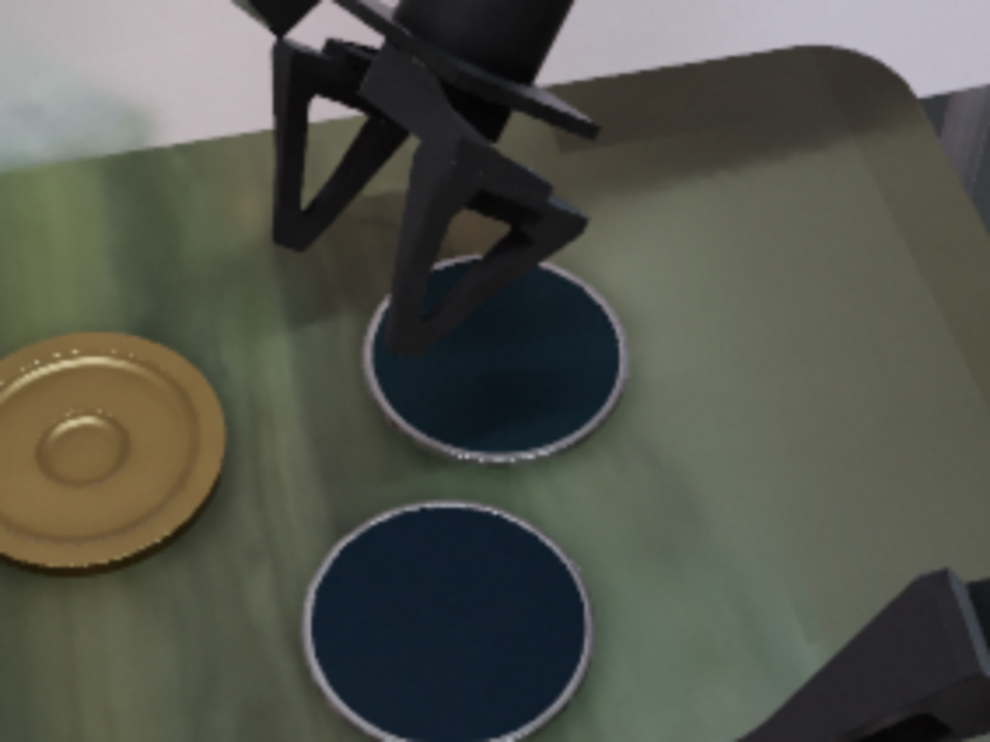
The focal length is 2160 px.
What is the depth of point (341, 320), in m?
0.886
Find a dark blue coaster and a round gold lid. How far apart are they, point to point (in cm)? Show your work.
Dark blue coaster: pixel (495, 614), depth ~ 78.3 cm
Round gold lid: pixel (82, 477), depth ~ 83.1 cm
Difference in the image plane ~ 16.2 cm
Depth difference = 83.1 - 78.3 = 4.8 cm
Total distance = sqrt(difference in the image plane**2 + depth difference**2) = sqrt(16.2**2 + 4.8**2) = 16.9 cm
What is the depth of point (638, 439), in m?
0.841
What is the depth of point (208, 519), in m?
0.820
